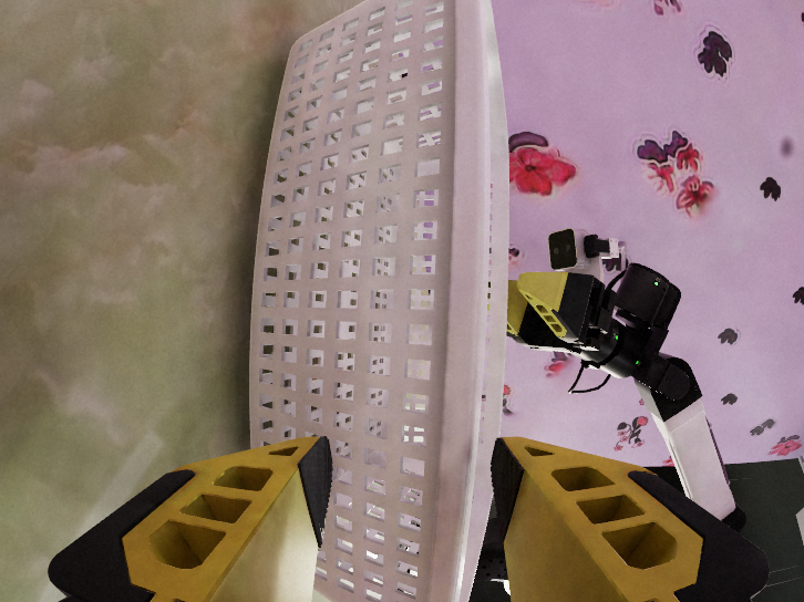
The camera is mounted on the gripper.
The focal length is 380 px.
| Gripper-view vertical move to the white plastic bin near (464, 115) | up |
| alignment offset from the gripper's centerline to pixel (367, 203) | 1.5 centimeters left, then 5.4 centimeters up |
| the white plastic bin near (464, 115) left/right of gripper | right |
| the white plastic bin near (464, 115) approach depth from the jaw tips | 3.8 centimeters |
| gripper lateral delta to pixel (504, 307) | 8.5 centimeters right |
